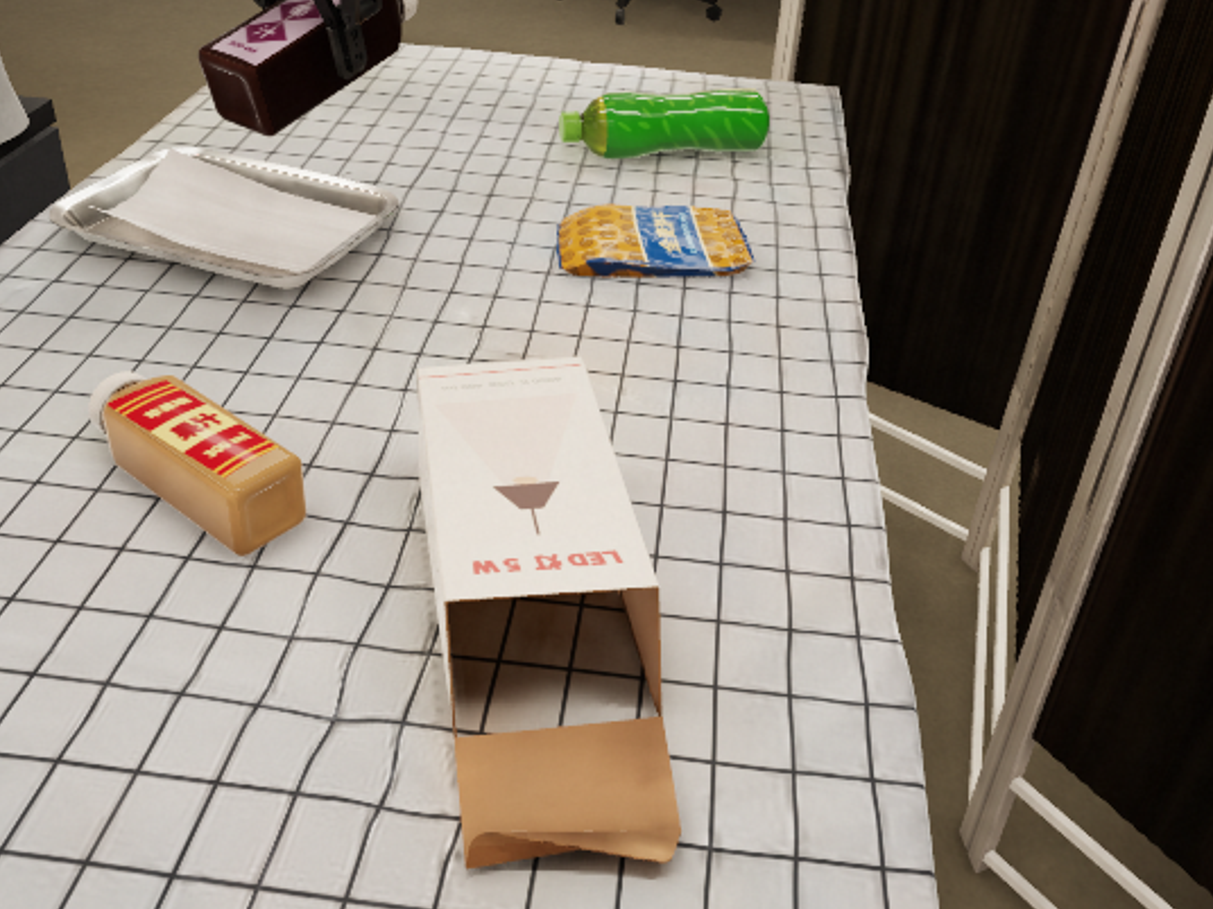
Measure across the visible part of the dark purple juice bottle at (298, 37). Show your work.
Physical size ≈ 6.8 cm
Opposite edges: (277, 2), (332, 94)
Size in the image = sqrt((332 - 277)^2 + (94 - 2)^2) = 107 px
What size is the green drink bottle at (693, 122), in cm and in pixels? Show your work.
Physical size ≈ 19.3 cm
Opposite edges: (581, 125), (769, 120)
Size in the image = sqrt((769 - 581)^2 + (125 - 120)^2) = 188 px
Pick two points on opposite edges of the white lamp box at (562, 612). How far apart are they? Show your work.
Physical size ≈ 10.6 cm
Opposite edges: (439, 627), (660, 601)
Size in the image = sqrt((660 - 439)^2 + (627 - 601)^2) = 223 px
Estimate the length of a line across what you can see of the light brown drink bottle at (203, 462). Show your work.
Physical size ≈ 6.5 cm
Opposite edges: (171, 506), (237, 418)
Size in the image = sqrt((237 - 171)^2 + (506 - 418)^2) = 110 px
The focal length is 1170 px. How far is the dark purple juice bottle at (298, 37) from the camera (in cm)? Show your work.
Depth = focal length * physical size / size in the image = 1170 * 6.8 / 107 = 74.4 cm
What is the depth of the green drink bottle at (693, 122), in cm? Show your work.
Depth = focal length * physical size / size in the image = 1170 * 19.3 / 188 = 120.1 cm
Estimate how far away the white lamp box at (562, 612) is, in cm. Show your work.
Depth = focal length * physical size / size in the image = 1170 * 10.6 / 223 = 55.6 cm
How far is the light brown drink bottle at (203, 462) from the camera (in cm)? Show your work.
Depth = focal length * physical size / size in the image = 1170 * 6.5 / 110 = 69.1 cm
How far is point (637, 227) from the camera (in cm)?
100.3
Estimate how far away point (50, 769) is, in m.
0.538
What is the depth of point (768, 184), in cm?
116.1
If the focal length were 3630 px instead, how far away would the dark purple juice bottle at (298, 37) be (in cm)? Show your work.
Depth = focal length * physical size / size in the image = 3630 * 6.8 / 107 = 230.7 cm
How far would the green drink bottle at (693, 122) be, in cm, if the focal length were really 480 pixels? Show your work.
Depth = focal length * physical size / size in the image = 480 * 19.3 / 188 = 49.3 cm
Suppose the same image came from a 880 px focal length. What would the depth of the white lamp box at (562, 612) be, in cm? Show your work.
Depth = focal length * physical size / size in the image = 880 * 10.6 / 223 = 41.8 cm
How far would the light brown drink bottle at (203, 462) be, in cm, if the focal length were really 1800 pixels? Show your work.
Depth = focal length * physical size / size in the image = 1800 * 6.5 / 110 = 106.4 cm
